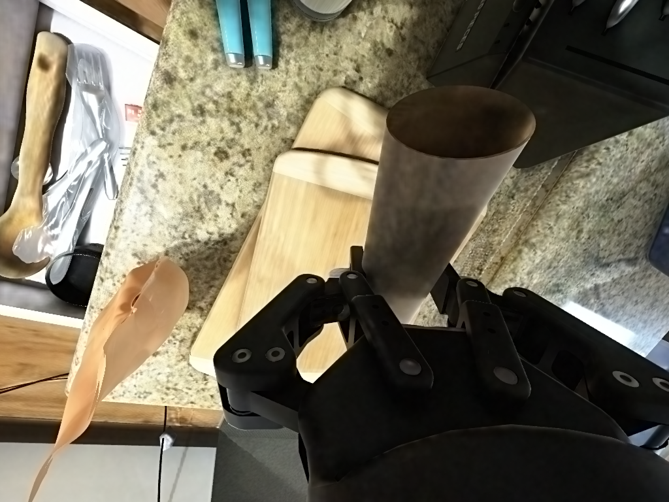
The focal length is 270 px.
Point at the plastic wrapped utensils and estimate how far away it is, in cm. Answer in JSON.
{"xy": [89, 65], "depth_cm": 33.5}
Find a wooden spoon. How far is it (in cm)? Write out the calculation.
Position in the image: (53, 58)
Opposite edges: (21, 278), (44, 31)
Size in the image = sqrt((44 - 21)^2 + (278 - 31)^2) = 248 px
Physical size: about 31.8 cm
Distance from the camera = focal length * physical size / size in the image = 270 * 31.8 / 248 = 34.6 cm
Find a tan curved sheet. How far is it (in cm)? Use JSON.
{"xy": [132, 331], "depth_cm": 22.0}
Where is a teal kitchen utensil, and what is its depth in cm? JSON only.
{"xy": [235, 33], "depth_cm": 25.6}
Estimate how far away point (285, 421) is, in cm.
7.7
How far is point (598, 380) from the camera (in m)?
0.079
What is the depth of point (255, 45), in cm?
26.7
